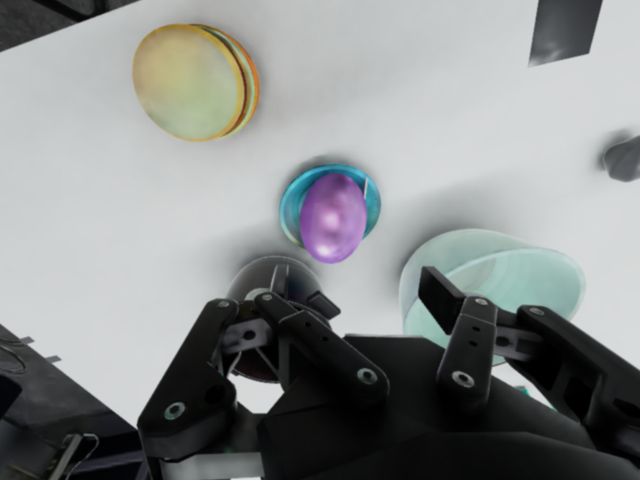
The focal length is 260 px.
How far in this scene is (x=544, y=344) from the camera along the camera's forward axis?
0.114 meters

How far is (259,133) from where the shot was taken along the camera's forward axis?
0.218 metres

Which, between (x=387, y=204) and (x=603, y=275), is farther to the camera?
(x=603, y=275)

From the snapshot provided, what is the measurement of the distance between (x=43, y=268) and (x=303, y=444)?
0.363 metres

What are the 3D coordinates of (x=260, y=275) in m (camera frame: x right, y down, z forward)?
(-0.060, 0.033, 0.243)

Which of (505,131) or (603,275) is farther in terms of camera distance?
(603,275)

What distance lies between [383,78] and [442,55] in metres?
0.047

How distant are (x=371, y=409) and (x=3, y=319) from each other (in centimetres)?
46.7

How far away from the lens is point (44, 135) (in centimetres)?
19.7

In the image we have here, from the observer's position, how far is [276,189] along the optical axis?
247mm

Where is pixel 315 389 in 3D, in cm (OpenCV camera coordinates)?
(-0.2, 4.3, 7.6)

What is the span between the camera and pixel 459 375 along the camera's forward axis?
74 millimetres

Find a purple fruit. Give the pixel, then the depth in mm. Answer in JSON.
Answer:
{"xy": [326, 207], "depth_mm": 202}

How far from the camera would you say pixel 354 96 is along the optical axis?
21.4 centimetres

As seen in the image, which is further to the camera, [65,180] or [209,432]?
[65,180]

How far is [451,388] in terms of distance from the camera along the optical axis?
71 mm

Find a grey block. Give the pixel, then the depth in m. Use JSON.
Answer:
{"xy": [622, 157], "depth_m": 0.248}

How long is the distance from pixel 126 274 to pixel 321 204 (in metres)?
0.244

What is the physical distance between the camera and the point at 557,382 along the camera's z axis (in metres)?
0.101
